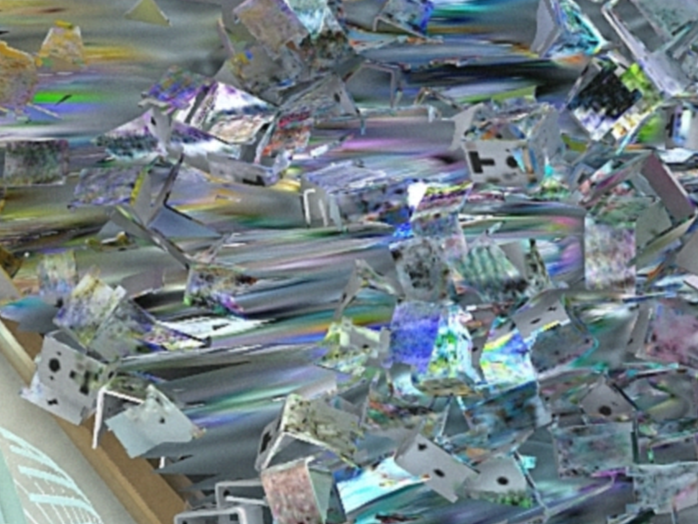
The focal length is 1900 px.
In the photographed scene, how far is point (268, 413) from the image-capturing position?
0.820 meters

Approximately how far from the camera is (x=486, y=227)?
832 mm

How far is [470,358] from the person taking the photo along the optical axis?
81.0 cm

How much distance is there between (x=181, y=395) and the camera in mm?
839

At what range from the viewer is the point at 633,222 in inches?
31.03

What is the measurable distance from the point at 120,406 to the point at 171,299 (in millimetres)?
53

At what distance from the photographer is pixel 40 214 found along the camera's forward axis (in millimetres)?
881

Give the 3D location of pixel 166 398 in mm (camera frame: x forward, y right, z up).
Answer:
(826, -79, -59)

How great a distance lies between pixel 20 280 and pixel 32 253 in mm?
13

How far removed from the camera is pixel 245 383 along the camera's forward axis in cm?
82.8

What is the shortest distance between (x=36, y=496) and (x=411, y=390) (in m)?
0.262

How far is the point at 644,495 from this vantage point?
78.4 cm

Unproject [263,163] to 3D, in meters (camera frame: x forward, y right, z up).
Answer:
(0.877, -0.039, 0.045)

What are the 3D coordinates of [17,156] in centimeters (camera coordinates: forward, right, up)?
(89.6, -15.7, 5.0)

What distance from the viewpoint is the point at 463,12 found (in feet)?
2.931
